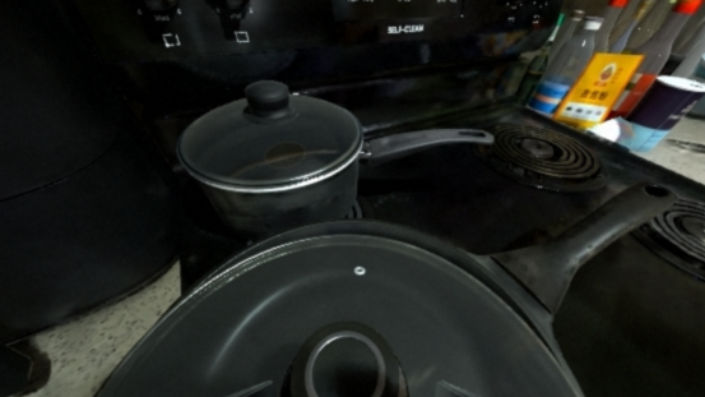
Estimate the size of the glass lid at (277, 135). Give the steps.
Actual size ≈ 19.0 cm
Opposite edges: (181, 135), (363, 135)
Size in pixels = 363 - 181 = 182 px
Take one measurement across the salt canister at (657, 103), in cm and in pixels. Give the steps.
Actual size ≈ 9.1 cm
Opposite edges: (646, 92), (676, 123)
Size in pixels = √((676 - 646)² + (123 - 92)²) = 43 px
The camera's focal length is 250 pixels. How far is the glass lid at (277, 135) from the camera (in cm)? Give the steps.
Distance = focal length × actual size / size in pixels = 250 × 19.0 / 182 = 26.1 cm
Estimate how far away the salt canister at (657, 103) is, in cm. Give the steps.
Distance = focal length × actual size / size in pixels = 250 × 9.1 / 43 = 52.9 cm
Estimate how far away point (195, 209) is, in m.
0.330
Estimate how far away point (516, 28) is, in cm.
46.4
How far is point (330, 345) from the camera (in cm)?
11.0
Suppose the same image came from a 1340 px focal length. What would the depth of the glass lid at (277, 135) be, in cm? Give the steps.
Distance = focal length × actual size / size in pixels = 1340 × 19.0 / 182 = 139.9 cm
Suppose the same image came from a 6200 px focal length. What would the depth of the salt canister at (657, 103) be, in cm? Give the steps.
Distance = focal length × actual size / size in pixels = 6200 × 9.1 / 43 = 1312.1 cm
